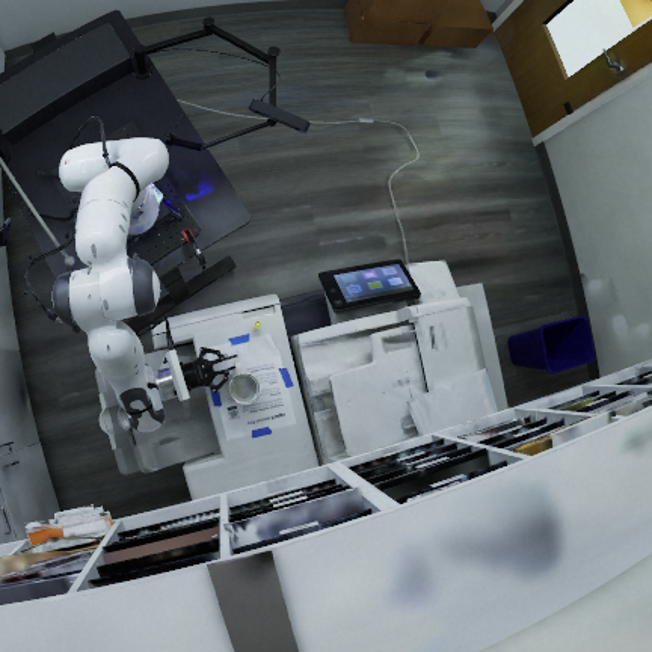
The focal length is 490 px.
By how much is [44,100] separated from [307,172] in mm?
1540

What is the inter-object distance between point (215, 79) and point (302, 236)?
3.548 ft

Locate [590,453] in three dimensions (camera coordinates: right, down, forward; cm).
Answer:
(46.9, 21.9, 75.4)

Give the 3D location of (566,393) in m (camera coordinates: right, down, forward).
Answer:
(0.657, 0.174, 1.213)

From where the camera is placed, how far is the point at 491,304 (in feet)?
9.07

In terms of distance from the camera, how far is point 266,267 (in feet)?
8.17

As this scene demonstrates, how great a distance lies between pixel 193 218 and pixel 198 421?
2.028 ft

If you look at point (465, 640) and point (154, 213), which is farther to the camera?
point (154, 213)

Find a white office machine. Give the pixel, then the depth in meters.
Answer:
(421, 349), 1.416 meters

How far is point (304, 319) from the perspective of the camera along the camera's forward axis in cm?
164.8

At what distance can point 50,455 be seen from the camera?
2.15 m

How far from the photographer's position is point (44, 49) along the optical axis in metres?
1.36

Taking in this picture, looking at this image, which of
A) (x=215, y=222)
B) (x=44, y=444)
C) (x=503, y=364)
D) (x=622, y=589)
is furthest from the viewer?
(x=503, y=364)

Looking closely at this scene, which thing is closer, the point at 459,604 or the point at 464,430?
the point at 459,604

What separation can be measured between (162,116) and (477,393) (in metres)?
1.33

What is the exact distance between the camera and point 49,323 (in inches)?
87.21

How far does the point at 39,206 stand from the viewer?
1.32 metres

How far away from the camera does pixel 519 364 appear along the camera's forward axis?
2674 millimetres

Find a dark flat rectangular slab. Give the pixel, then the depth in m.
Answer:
[276, 646], 0.597 m
